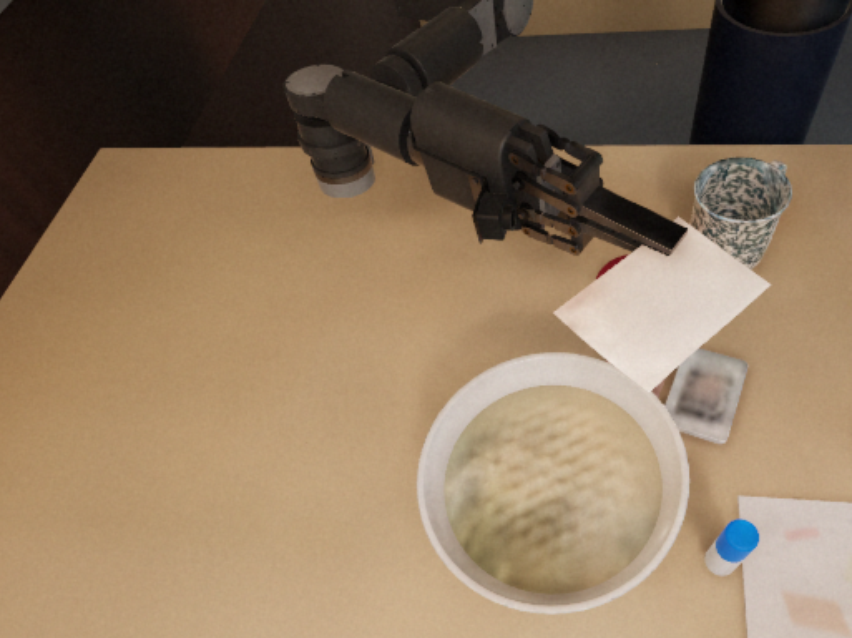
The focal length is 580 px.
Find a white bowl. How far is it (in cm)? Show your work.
Location: (577, 484)
Endpoints: (460, 390), (645, 576)
Size in pixels = sqrt((645 - 460)^2 + (576 - 390)^2) = 262 px
Physical size ≈ 20.3 cm
Depth = focal length * physical size / size in pixels = 580 * 20.3 / 262 = 44.9 cm
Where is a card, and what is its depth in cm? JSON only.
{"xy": [665, 293], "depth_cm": 35.8}
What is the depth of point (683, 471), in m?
0.43
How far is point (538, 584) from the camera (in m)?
0.42
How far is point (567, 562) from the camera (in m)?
0.42
